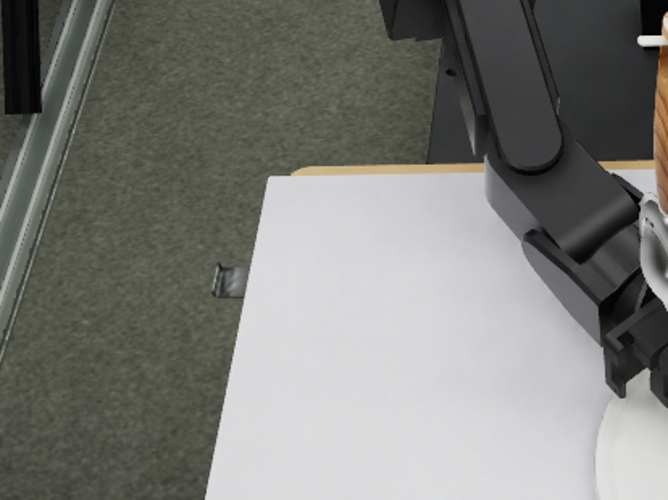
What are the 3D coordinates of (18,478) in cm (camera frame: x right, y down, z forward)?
(-36.7, 26.4, 171.0)

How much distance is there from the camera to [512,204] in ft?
2.984

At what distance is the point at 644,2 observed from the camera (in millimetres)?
1496

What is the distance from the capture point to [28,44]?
193.4cm

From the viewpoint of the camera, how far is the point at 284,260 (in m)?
1.050

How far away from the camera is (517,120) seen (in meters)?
0.901

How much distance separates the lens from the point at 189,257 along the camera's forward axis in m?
1.843

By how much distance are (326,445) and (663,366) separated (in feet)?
0.792

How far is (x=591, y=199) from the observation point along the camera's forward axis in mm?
888

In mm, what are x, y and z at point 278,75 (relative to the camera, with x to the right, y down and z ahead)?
(-78, -247, 1995)

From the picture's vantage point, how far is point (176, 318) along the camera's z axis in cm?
179.2

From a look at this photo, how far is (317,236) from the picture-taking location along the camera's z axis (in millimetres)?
1056

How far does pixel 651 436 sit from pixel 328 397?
0.217 meters

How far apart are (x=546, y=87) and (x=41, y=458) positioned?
1003 millimetres

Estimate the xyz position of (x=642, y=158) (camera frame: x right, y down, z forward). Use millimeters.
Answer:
(323, -95, 1475)
